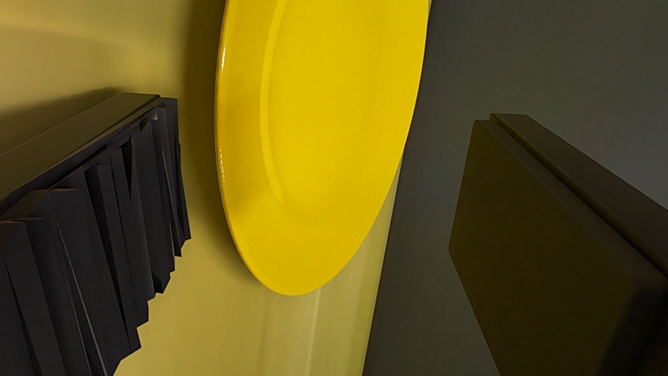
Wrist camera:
<question>Give me the range from the camera to the yellow plate located at <314, 182>. I need it in centimetres.</question>
<answer>15.6 cm</answer>
<question>Work out which of the spot at <227, 78> and the spot at <135, 141> is closer to the camera.</question>
<answer>the spot at <135, 141></answer>
<question>Camera distance of the spot at <352, 193>? I need it in centimetres.</question>
<answer>18.5 cm</answer>
<question>Find the depth of the spot at <372, 175>. I need it in centimetres.</question>
<answer>19.7 cm</answer>
